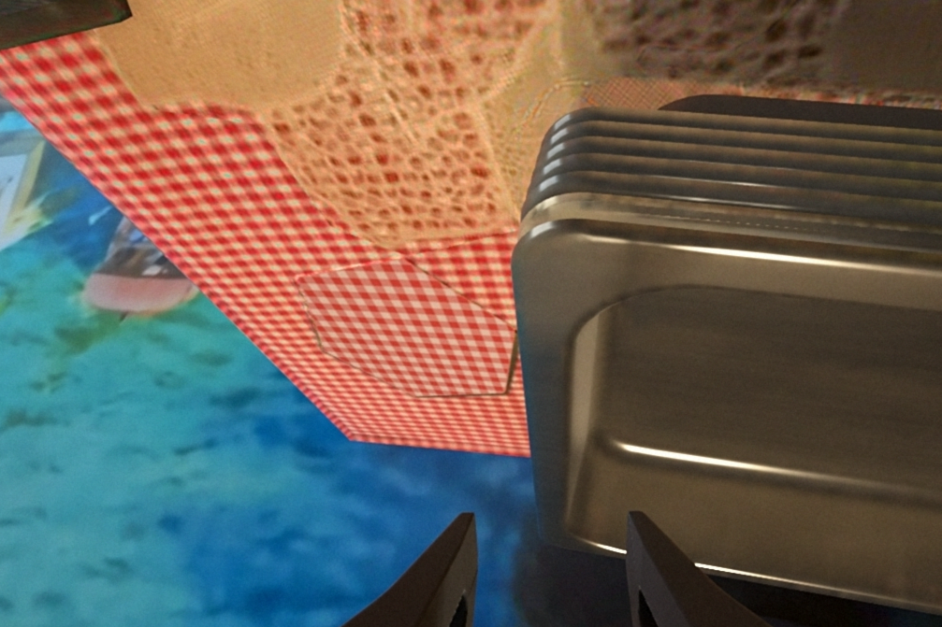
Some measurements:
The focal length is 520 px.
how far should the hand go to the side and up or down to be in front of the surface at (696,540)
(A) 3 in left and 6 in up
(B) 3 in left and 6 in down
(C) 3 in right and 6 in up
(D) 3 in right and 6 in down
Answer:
D
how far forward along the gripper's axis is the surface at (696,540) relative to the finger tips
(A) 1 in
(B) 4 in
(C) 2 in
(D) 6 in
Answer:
D
